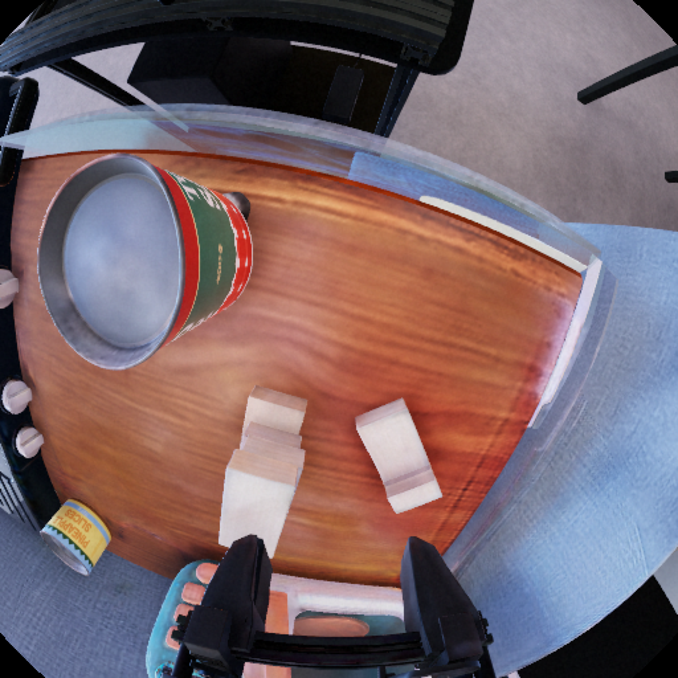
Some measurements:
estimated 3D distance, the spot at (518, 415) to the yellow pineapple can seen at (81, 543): 15.2 inches
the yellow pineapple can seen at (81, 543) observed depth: 6.8 inches
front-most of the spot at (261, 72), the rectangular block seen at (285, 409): the rectangular block seen at (285, 409)
